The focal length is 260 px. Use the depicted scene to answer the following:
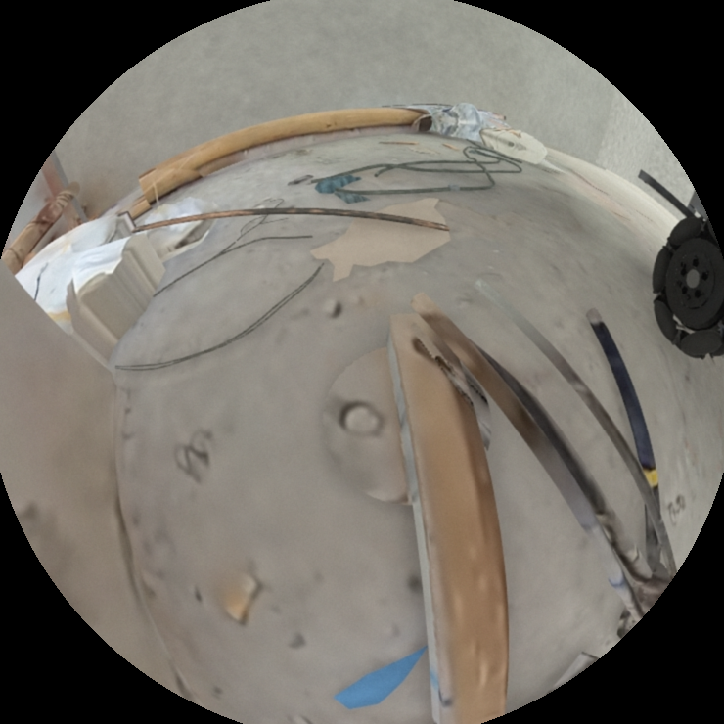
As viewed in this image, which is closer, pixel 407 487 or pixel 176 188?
pixel 407 487

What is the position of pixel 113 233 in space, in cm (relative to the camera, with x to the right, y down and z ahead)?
(-40.4, -21.2, 24.7)

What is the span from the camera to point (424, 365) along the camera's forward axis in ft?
0.337

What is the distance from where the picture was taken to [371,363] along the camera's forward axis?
0.427 feet

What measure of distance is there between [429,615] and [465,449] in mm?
67

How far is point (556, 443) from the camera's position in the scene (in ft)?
0.303

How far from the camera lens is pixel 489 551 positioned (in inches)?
2.51

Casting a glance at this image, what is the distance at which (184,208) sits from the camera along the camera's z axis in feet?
0.663

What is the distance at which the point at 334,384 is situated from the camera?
4.92 inches

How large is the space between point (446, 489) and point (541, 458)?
0.109ft

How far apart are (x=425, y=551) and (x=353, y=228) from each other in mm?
229

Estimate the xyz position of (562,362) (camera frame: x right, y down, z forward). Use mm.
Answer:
(99, 0, 102)

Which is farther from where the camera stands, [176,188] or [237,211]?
[176,188]

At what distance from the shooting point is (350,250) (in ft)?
0.612

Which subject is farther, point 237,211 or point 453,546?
point 237,211

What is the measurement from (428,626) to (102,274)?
304mm

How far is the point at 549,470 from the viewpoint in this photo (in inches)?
2.48

